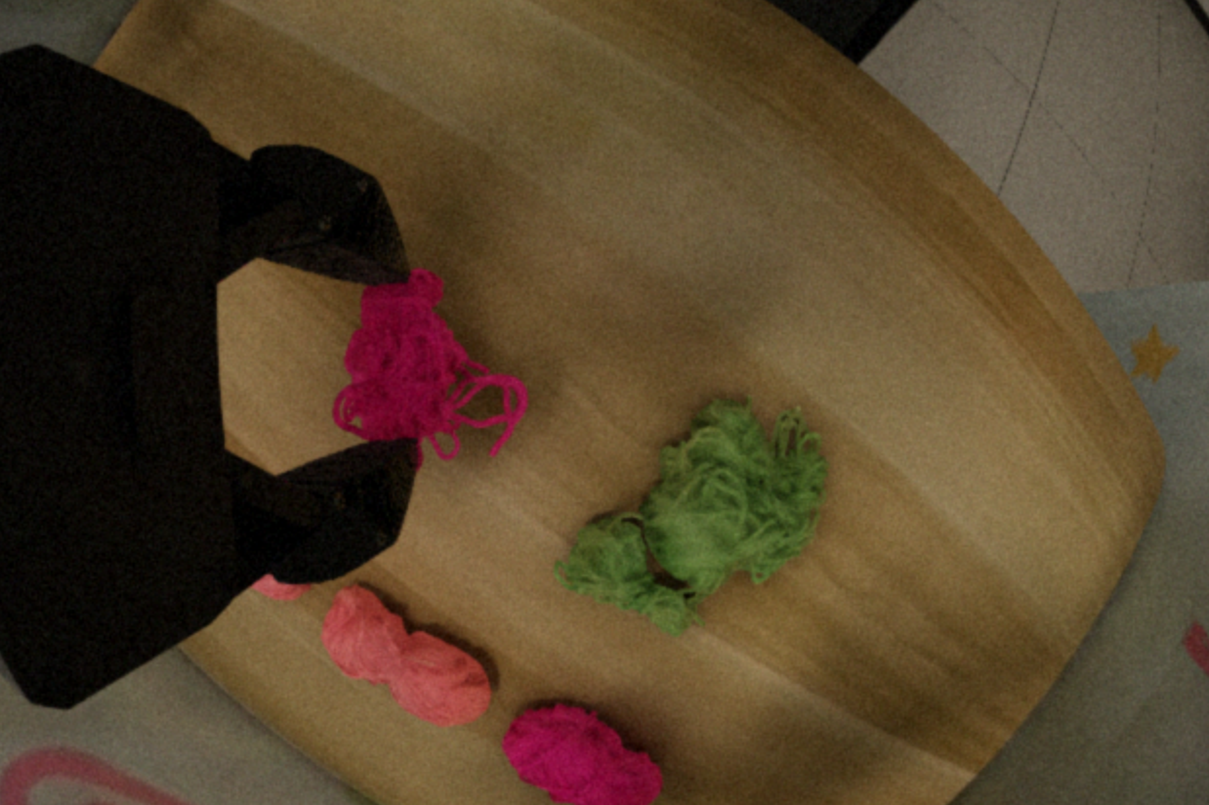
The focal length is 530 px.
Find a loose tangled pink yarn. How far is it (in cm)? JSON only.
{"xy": [381, 389], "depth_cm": 18.1}
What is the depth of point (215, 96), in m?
0.254
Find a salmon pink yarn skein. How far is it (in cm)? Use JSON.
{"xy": [430, 690], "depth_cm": 23.1}
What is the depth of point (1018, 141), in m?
0.978
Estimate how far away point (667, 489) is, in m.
0.242
